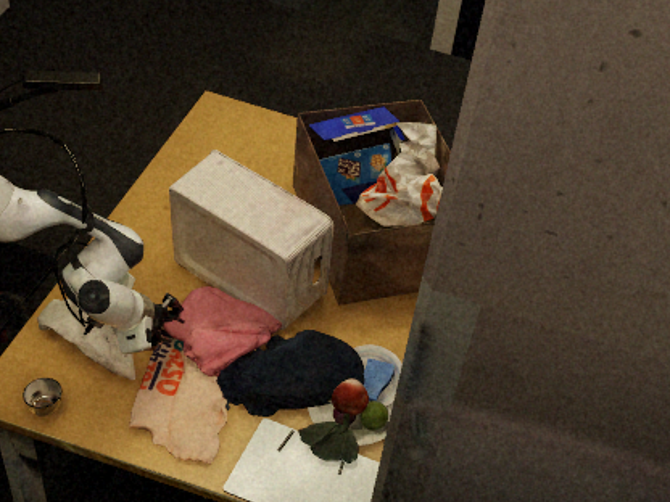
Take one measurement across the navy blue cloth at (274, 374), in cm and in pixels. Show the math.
Physical size ≈ 33.3 cm
Edges: (219, 386), (360, 357)
Size in the image = √((360 − 219)² + (386 − 357)²) = 144 px
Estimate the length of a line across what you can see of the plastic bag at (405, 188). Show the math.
Physical size ≈ 28.4 cm
Edges: (386, 226), (436, 132)
Size in the image = √((436 − 386)² + (226 − 132)²) = 106 px
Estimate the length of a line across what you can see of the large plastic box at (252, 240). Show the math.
Physical size ≈ 46.2 cm
Edges: (169, 187), (328, 288)
Size in the image = √((328 − 169)² + (288 − 187)²) = 188 px
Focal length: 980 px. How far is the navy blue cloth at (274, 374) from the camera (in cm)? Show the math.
Distance from the camera = focal length × physical size / size in the image = 980 × 33.3 / 144 = 226.6 cm
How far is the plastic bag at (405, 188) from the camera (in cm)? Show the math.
Distance from the camera = focal length × physical size / size in the image = 980 × 28.4 / 106 = 262.6 cm
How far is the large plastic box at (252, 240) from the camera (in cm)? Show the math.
Distance from the camera = focal length × physical size / size in the image = 980 × 46.2 / 188 = 240.8 cm
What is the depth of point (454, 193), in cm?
136.0
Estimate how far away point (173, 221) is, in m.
2.398
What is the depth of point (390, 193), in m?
2.607
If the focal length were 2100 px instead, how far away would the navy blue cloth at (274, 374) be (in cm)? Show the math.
Distance from the camera = focal length × physical size / size in the image = 2100 × 33.3 / 144 = 485.6 cm
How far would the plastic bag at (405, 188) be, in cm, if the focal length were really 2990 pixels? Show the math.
Distance from the camera = focal length × physical size / size in the image = 2990 × 28.4 / 106 = 801.1 cm
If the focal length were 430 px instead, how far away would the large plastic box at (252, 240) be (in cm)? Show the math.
Distance from the camera = focal length × physical size / size in the image = 430 × 46.2 / 188 = 105.7 cm
